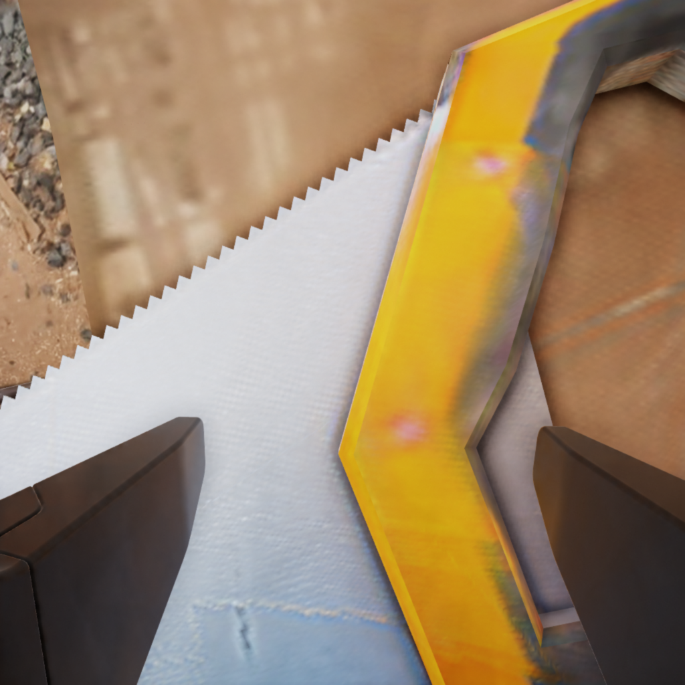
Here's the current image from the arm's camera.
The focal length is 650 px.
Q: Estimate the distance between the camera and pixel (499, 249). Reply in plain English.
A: The picture puts pixel (499, 249) at a depth of 5.2 inches.
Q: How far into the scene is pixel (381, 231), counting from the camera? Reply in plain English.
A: From where the picture was taken, pixel (381, 231) is about 5.6 inches away.
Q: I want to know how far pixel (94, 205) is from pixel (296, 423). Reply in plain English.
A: distance from pixel (94, 205) to pixel (296, 423) is roughly 2.9 inches
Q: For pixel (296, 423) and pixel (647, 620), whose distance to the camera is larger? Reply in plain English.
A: Depth comparison of pixel (296, 423) and pixel (647, 620): the farther is pixel (296, 423).
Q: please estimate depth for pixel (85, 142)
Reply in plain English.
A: Relative to the camera, pixel (85, 142) sits at a depth of 6.2 inches.
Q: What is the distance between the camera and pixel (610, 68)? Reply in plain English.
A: Pixel (610, 68) appears at a camera distance of 5.5 inches.
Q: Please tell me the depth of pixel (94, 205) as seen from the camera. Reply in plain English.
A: The range from the camera to pixel (94, 205) is 6.2 inches.
